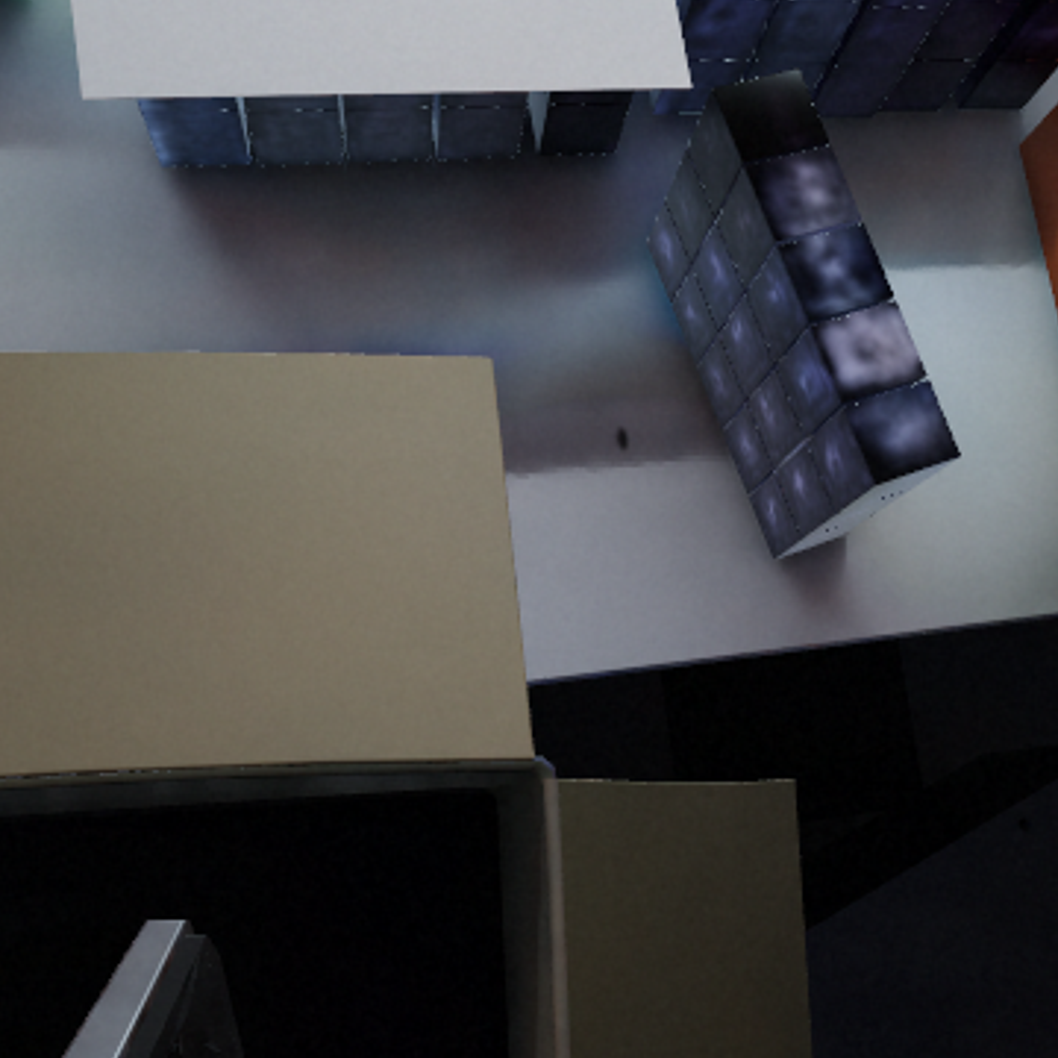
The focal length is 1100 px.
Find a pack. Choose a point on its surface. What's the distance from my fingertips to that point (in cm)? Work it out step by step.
Where the fingertips would meet: pixel (676, 1019), depth ~ 10.9 cm
Pack: pixel (841, 386), depth ~ 46.3 cm
Ahead = object depth - fingertip depth = 46.3 - 10.9 = 35.4 cm
Right of the fingertips ~ 8.0 cm
Down from the fingertips ~ -14.3 cm
Straight-line distance = sqrt(ahead**2 + right**2 + down**2) = sqrt(35.4**2 + 8.0**2 + (-14.3)**2) = 39.0 cm
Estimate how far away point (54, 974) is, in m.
0.44
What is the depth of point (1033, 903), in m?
1.00
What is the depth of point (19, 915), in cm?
44.1
